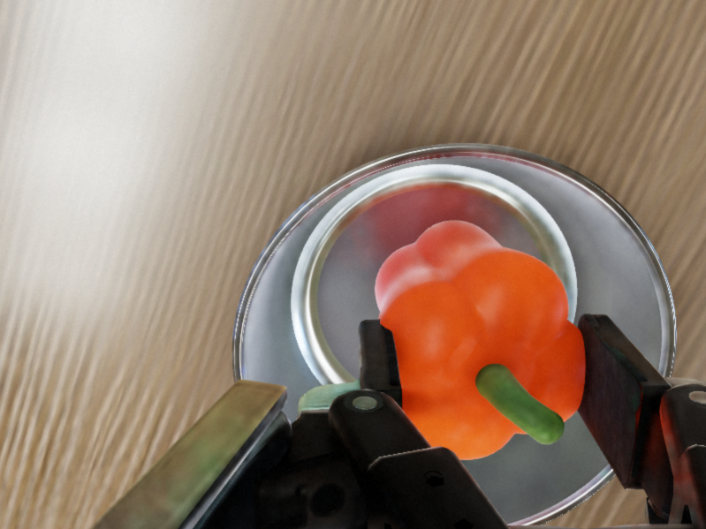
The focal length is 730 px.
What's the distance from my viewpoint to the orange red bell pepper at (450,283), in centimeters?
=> approximately 15.7 cm
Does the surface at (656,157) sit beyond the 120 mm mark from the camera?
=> yes
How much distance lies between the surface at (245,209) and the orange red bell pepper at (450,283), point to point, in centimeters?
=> approximately 9.5 cm
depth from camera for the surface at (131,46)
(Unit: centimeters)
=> approximately 21.5 cm
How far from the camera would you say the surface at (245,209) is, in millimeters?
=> approximately 231 mm
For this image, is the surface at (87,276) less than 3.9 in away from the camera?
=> no
